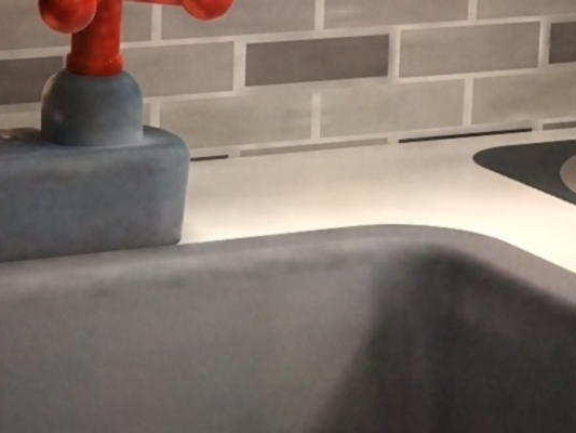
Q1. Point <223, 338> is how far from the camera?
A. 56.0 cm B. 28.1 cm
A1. A

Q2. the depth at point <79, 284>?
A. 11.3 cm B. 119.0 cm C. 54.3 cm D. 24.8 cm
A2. C

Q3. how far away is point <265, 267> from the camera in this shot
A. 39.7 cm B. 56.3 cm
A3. B

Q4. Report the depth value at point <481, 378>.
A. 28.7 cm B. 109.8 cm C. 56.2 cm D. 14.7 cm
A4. C

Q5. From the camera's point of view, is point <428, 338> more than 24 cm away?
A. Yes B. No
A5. A

